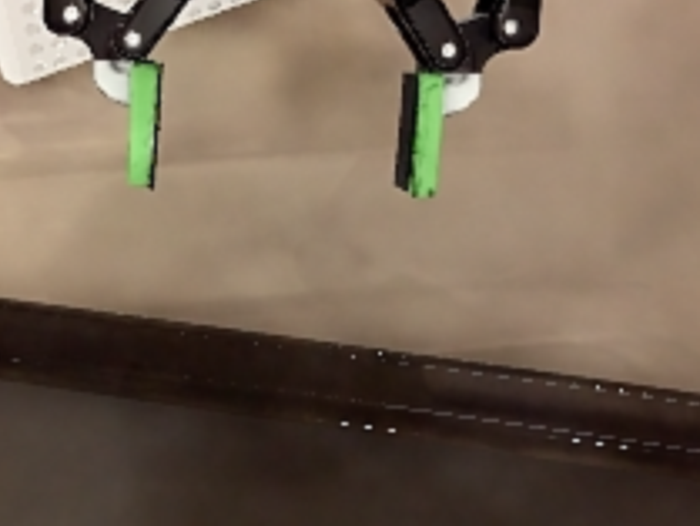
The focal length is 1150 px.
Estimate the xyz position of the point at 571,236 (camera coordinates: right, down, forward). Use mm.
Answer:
(95, -11, 524)

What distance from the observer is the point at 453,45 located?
34.9 centimetres

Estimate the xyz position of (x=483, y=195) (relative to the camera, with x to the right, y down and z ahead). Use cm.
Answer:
(5.9, -3.0, 53.5)

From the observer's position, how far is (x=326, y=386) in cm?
44.8

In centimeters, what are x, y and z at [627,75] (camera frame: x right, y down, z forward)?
(13.3, -9.0, 59.2)

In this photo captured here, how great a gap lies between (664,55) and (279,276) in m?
0.237

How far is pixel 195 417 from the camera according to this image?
1.458 feet

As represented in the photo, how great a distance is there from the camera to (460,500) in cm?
43.1

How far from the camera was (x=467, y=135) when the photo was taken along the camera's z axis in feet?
1.832

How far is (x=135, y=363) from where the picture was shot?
1.470 feet

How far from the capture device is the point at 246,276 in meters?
0.496

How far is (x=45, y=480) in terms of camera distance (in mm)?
419

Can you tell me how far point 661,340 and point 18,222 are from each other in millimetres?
279

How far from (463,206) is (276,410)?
14.0cm

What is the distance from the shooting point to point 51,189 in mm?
519

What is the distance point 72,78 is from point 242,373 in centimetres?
20.3
